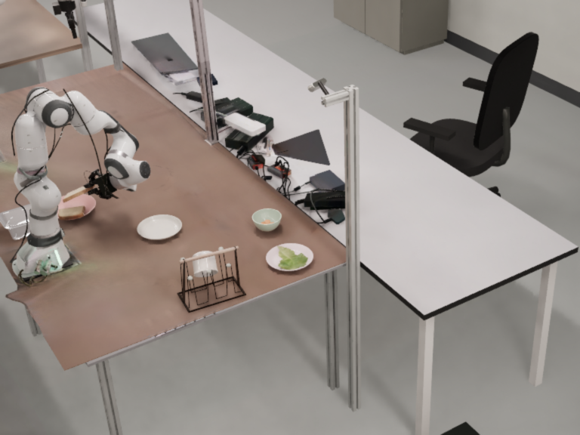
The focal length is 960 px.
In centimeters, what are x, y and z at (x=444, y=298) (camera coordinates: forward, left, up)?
(352.7, -56.9, -29.9)

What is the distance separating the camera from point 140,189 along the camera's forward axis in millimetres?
4262

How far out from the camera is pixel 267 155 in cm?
449.1

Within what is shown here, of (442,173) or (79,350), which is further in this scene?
(442,173)

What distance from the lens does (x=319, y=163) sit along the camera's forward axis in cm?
440.9

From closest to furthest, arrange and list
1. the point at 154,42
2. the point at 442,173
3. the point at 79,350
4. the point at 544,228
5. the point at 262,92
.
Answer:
the point at 79,350 < the point at 544,228 < the point at 442,173 < the point at 262,92 < the point at 154,42

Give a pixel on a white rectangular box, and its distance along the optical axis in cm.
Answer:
(236, 118), 465.8 cm

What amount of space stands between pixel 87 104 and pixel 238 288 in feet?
2.924

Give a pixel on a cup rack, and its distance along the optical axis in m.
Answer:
(189, 260), 3.460 m

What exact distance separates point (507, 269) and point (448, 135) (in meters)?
1.168

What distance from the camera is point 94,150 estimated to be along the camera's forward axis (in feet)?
15.064

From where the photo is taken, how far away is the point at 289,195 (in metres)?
4.168

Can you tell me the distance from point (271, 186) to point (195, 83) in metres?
1.236

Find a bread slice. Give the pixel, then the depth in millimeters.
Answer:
[71,213], 4037 millimeters

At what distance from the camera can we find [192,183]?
4286 millimetres

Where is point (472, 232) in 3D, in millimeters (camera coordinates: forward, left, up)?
(3884, -740, -60)

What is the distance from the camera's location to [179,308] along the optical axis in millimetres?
3529

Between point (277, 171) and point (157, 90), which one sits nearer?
point (277, 171)

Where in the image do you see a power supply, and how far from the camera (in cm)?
[234,142], 454.4 cm

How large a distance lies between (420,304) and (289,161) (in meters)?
1.204

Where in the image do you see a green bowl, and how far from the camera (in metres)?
[258,215], 3.963 metres

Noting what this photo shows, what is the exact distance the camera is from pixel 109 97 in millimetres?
5089

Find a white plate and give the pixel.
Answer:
[150, 225]
